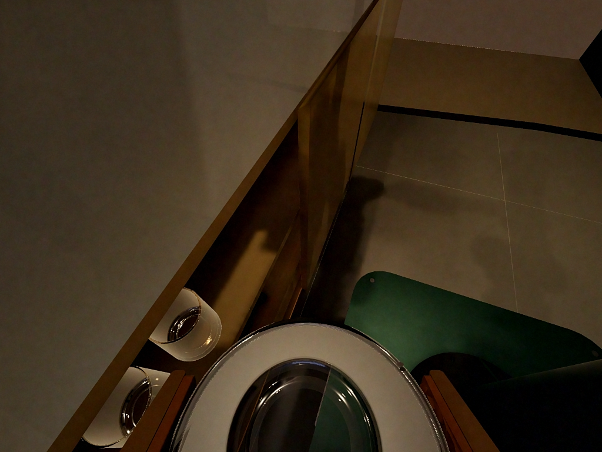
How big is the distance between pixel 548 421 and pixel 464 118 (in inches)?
62.07

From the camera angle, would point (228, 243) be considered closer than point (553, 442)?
No

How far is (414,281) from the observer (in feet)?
1.96

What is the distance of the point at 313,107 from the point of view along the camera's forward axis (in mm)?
352

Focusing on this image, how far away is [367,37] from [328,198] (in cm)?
37.6

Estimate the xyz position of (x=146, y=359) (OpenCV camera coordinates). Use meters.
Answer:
(-0.221, 0.190, 0.374)

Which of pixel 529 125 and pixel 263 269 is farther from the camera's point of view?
pixel 529 125

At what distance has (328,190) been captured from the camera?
26.63 inches

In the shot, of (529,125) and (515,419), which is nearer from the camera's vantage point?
(515,419)

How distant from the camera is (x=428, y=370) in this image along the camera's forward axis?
0.48 m

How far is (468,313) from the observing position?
0.55 meters

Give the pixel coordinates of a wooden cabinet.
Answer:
(341, 110)

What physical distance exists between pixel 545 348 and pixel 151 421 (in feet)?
2.31

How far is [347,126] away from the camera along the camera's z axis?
669 millimetres

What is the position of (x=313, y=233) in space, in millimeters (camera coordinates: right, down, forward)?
(29, 18, 627)

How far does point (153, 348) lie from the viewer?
1.256ft

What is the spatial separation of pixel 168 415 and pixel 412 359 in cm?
53.9

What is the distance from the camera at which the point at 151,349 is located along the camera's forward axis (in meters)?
0.38
